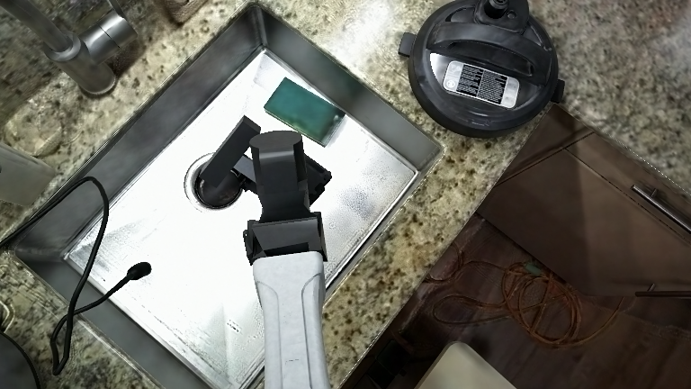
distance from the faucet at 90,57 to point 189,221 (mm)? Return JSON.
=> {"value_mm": 307}
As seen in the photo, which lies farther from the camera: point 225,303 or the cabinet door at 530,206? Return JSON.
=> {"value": "cabinet door at 530,206"}
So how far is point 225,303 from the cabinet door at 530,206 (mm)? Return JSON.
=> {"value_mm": 797}
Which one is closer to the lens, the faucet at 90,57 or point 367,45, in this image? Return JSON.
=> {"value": "faucet at 90,57"}
